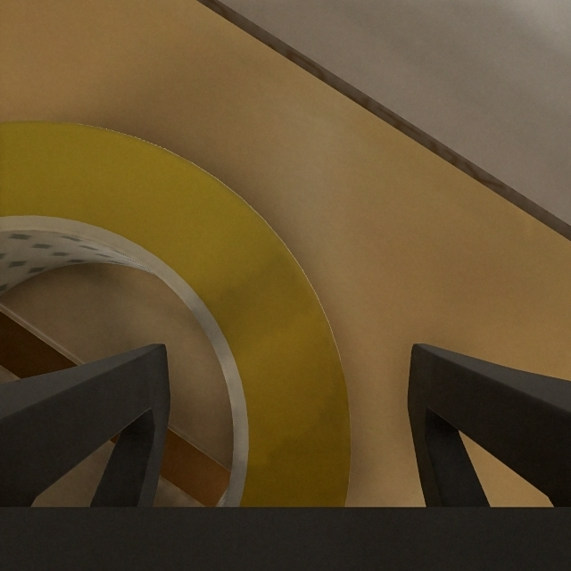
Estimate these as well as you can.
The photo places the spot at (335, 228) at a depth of 15.5 cm.
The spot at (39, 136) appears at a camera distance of 11.3 cm.
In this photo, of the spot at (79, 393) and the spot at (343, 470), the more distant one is the spot at (343, 470).
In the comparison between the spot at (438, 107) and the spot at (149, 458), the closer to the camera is the spot at (149, 458).
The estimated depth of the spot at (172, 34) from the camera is 16.0 cm.
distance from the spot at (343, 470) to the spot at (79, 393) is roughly 5.3 cm
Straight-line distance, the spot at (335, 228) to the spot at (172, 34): 6.7 cm.
